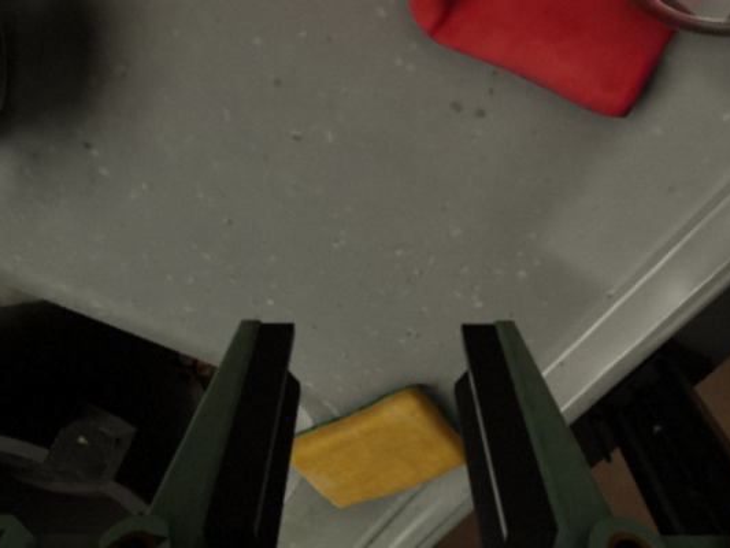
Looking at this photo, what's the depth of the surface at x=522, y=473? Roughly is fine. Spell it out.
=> Nine centimetres
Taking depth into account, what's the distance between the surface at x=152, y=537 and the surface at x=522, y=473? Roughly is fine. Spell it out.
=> Six centimetres
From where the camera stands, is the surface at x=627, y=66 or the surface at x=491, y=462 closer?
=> The surface at x=491, y=462
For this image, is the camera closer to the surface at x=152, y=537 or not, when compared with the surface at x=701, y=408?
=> Yes
